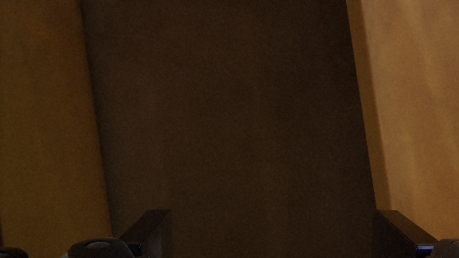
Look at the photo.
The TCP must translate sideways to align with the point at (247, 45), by 1.1 cm left.
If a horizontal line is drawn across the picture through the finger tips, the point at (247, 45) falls above it.
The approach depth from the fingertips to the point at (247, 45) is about 26.0 cm.
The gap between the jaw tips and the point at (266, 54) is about 27.3 cm.
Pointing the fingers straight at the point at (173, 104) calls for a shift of 7.5 cm left and 4.1 cm up.
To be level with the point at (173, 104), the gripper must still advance 25.3 cm.
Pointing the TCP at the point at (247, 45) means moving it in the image up.
